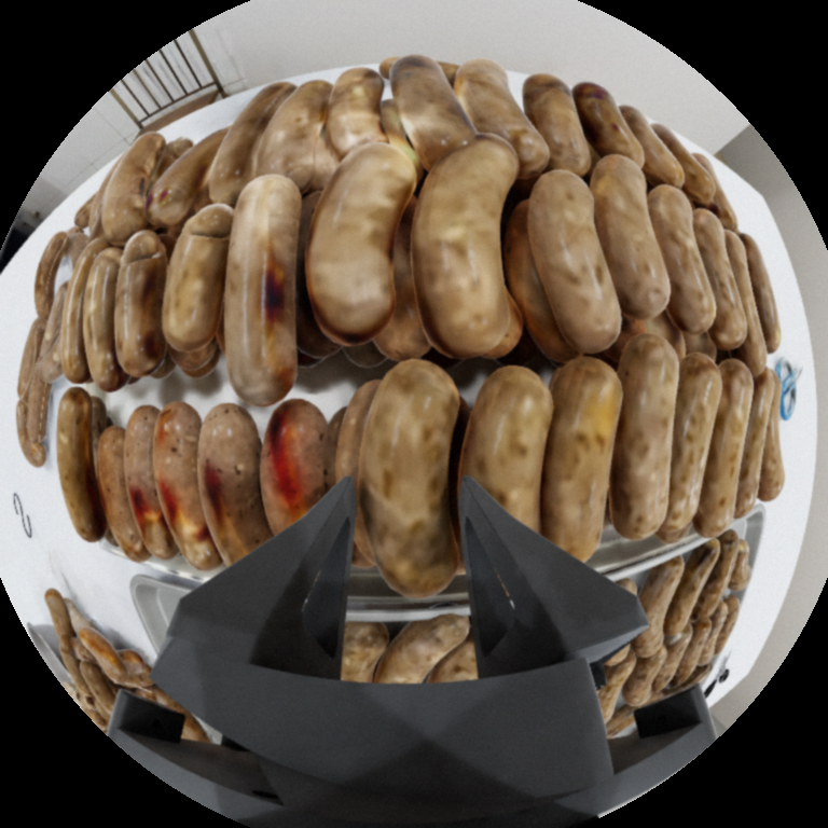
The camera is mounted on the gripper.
- How wide do my fingers need to spread to hold the sausage at pixel (391, 528)?
- Roughly 1.3 inches.
- From where this photo was taken, how far away is the sausage at pixel (391, 528)?
- Around 4.0 inches.
